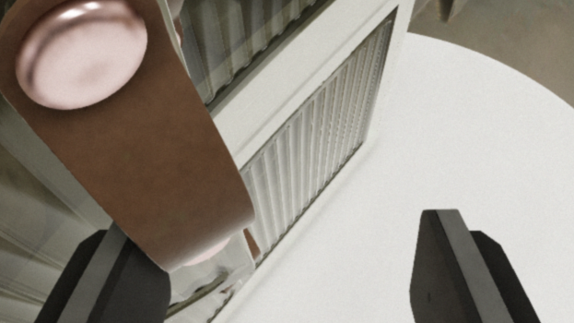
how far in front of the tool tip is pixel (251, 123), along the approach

15.7 centimetres along the approach axis.

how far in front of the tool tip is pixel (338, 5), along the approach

18.5 centimetres along the approach axis.

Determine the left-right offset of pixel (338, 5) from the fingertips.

2.2 centimetres right, roughly.

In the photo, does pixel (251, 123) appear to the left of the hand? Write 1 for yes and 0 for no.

1

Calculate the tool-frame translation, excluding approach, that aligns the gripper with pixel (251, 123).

Shift 2.3 centimetres left and 3.6 centimetres down.

